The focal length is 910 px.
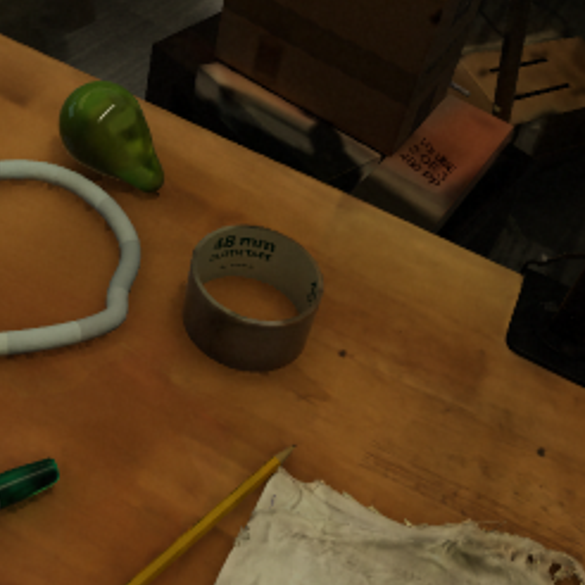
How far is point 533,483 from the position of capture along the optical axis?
58.6 cm

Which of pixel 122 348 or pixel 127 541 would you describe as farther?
pixel 122 348

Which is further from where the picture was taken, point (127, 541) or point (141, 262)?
point (141, 262)

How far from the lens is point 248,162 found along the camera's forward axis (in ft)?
2.378

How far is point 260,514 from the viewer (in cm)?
51.0

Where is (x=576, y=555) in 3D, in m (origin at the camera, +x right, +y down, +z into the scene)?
(0.165, 0.151, 0.561)

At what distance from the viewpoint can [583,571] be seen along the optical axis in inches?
21.45

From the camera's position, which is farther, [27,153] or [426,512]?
[27,153]

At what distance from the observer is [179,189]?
688 millimetres

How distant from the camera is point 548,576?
1.757 ft

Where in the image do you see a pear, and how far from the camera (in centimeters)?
(112, 127), 64.0 centimeters

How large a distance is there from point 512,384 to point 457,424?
58 mm

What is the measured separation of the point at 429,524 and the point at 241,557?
0.119 m

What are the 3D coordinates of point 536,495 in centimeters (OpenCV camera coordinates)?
(14.8, 12.2, 58.1)

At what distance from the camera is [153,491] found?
0.526 m

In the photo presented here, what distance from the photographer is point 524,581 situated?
0.532 meters

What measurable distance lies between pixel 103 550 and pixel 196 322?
14.9 cm
